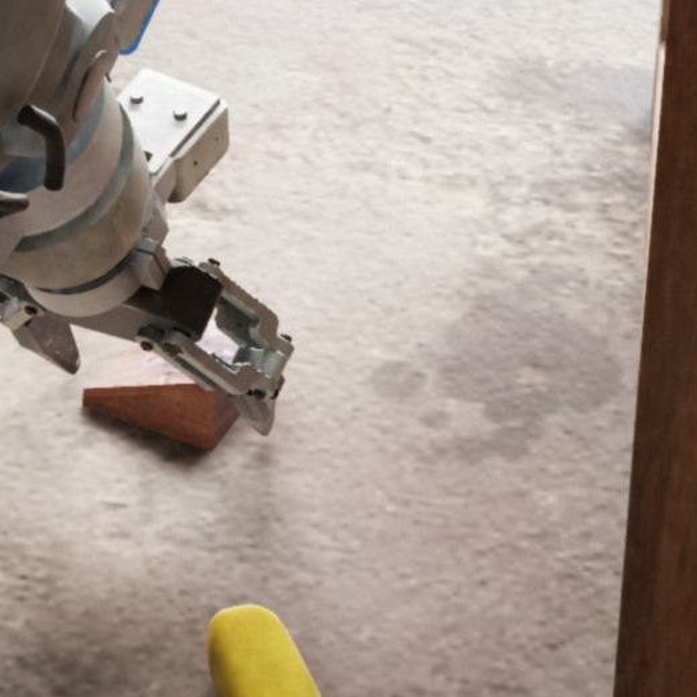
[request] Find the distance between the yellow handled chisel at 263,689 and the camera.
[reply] It's about 122 cm away.
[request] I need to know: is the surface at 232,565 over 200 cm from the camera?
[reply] No
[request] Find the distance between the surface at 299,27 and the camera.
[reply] Approximately 167 cm.
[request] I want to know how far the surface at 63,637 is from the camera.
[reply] 129 cm from the camera.
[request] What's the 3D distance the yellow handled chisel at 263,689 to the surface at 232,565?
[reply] Approximately 12 cm.
